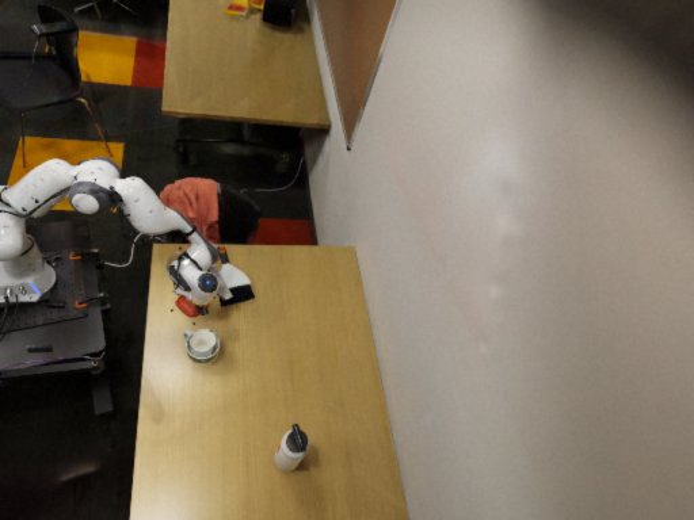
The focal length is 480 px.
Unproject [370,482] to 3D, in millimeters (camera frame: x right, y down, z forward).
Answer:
(85, 798, 1711)

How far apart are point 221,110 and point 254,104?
0.19 metres

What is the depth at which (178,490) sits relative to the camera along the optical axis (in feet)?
5.10

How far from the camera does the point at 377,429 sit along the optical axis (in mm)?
1825

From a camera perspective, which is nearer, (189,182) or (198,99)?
(189,182)

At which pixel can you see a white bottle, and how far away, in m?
(292, 462), 1.556 m

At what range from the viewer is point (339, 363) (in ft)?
6.37

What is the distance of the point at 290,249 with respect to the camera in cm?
220.1

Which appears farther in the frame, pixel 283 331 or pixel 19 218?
pixel 283 331

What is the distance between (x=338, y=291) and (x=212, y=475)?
35.02 inches

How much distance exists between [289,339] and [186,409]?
467mm

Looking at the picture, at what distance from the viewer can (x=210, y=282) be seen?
1.59 m

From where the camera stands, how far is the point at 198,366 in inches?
70.80

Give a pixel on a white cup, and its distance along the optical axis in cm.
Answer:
[208, 339], 180.2 cm

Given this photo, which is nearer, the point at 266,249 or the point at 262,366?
the point at 262,366

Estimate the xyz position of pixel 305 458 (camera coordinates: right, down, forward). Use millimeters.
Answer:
(-147, 708, 1705)

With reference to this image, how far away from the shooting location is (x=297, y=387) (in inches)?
72.54

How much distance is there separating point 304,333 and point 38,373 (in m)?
1.00

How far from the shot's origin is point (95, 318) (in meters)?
1.75
